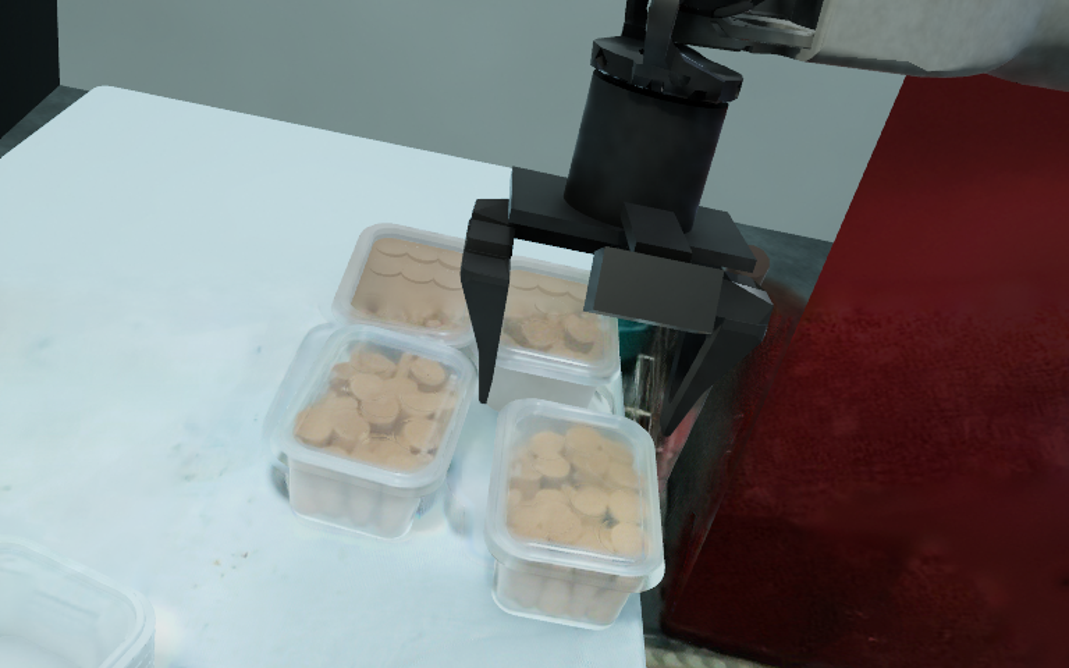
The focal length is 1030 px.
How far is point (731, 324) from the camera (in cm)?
42.9
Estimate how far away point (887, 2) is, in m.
0.405
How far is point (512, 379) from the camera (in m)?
0.564
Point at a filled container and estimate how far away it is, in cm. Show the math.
Position in the image: (544, 496)
Endpoints: (487, 504), (660, 525)
Size in pixels = √((660 - 487)² + (525 - 504)²) = 174 px
Actual size ≈ 7.9 cm
Depth = focal length · actual size / size in pixels = 1030 · 7.9 / 174 = 46.8 cm
